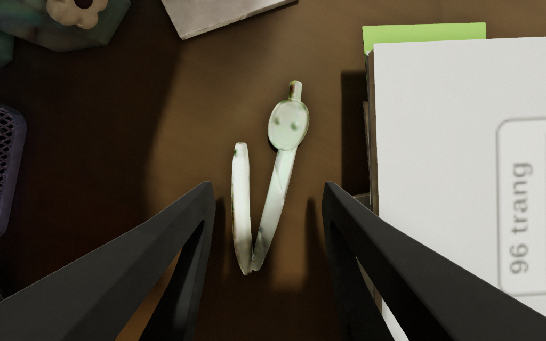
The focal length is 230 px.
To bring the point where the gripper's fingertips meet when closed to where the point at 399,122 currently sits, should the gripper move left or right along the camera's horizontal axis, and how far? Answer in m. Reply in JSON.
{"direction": "right", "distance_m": 0.048}

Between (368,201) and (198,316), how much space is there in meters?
0.116

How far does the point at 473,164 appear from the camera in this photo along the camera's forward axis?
86 mm

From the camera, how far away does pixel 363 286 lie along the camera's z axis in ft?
0.242

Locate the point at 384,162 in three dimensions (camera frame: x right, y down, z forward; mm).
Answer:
(41, -3, 86)

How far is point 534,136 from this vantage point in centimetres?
8.6

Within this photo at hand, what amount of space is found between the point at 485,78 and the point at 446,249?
6.4 centimetres

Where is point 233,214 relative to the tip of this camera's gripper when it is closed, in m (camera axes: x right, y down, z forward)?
(-0.019, 0.014, 0.027)

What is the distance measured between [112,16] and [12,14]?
0.034 meters

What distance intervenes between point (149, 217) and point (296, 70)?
0.110 metres

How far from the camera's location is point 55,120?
12.0 cm

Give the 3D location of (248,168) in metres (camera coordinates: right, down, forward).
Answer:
(-0.012, -0.001, 0.119)

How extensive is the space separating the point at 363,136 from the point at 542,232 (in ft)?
0.248

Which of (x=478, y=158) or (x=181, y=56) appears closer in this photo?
(x=478, y=158)

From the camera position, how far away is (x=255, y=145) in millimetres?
122

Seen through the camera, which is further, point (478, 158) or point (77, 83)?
point (77, 83)

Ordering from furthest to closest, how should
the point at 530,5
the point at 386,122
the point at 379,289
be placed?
1. the point at 530,5
2. the point at 386,122
3. the point at 379,289

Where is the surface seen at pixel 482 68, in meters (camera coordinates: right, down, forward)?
(0.076, -0.037, 0.085)

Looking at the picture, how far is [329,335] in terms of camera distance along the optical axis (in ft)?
0.453

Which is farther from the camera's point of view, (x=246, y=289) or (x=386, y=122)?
(x=246, y=289)

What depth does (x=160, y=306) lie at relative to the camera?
71mm

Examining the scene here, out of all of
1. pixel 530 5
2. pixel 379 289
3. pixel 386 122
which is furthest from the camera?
pixel 530 5

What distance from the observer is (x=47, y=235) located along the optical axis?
12.9cm

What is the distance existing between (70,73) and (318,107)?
0.125 m

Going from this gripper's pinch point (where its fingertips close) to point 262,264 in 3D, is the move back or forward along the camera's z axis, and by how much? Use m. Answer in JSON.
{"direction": "forward", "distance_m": 0.032}

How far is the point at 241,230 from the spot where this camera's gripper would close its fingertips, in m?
0.039

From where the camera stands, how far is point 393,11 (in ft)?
0.371
